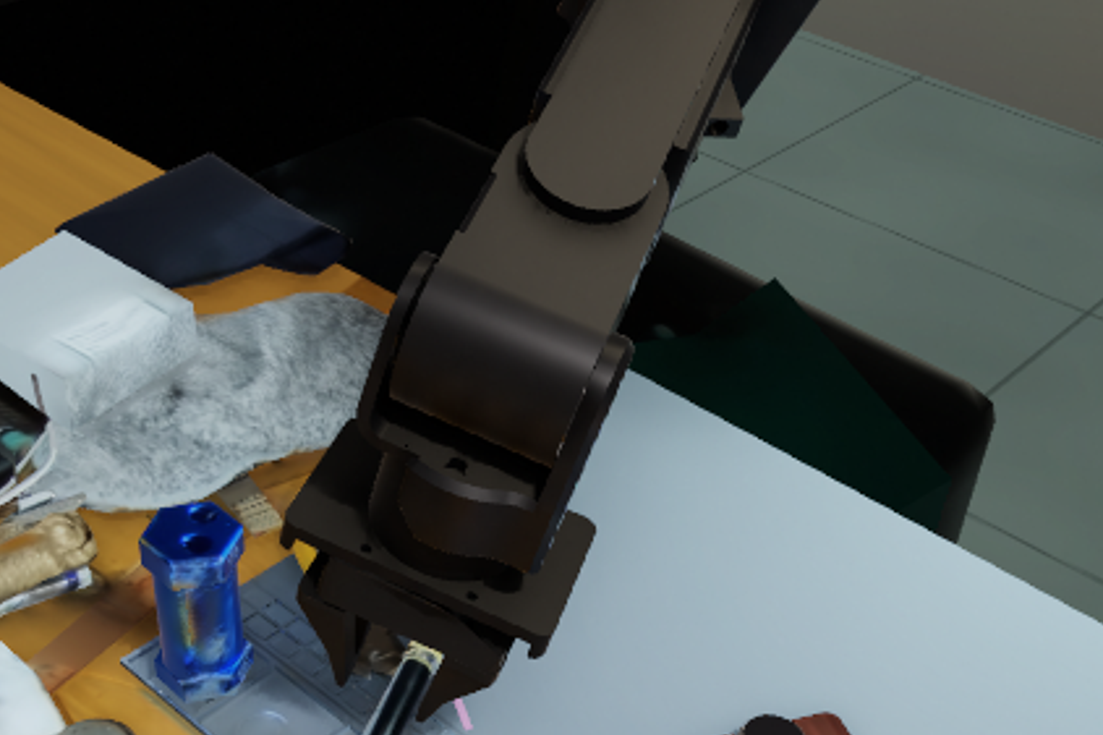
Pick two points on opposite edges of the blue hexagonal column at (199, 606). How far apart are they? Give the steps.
Actual span ≈ 8.4 cm
Edges: (186, 504), (212, 698)
Span in the image = √((212 - 186)² + (698 - 504)²) = 196 px
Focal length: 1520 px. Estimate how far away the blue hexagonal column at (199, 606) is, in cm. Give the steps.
Distance = focal length · actual span / span in the image = 1520 · 8.4 / 196 = 65.1 cm
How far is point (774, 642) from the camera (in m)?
0.67
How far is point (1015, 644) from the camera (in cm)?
67.7
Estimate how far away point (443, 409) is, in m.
0.48
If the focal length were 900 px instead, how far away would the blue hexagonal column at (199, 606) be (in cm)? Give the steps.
Distance = focal length · actual span / span in the image = 900 · 8.4 / 196 = 38.6 cm
